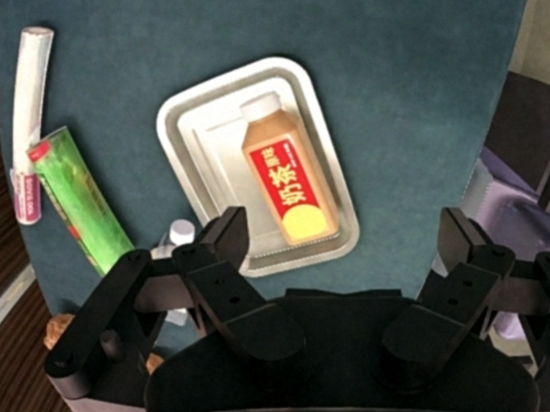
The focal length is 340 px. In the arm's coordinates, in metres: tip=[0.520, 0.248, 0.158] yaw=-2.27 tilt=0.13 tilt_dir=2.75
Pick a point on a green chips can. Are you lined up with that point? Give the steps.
Green chips can: pixel (99, 248)
Spot straight below the gripper: (334, 107)
Offset right in the picture ≈ -0.300 m
Offset up in the picture ≈ -0.142 m
Picture right, in the arm's axes = (cos(yaw), sin(yaw)) = (cos(-2.27), sin(-2.27)) = (-0.644, -0.765)
Picture up, in the arm's axes = (-sin(yaw), cos(yaw)) = (0.765, -0.644)
Move = offset right × picture right + offset up × picture up = -0.300 × (-0.644, -0.765) + (-0.142) × (0.765, -0.644) = (0.085, 0.321) m
Target = tip + move = (0.520, 0.248) + (0.085, 0.321) = (0.605, 0.569) m
Length of the move = √(0.085² + 0.321²) = 0.332 m
Lined up (within 0.02 m)? 0.332 ≥ 0.02, so no
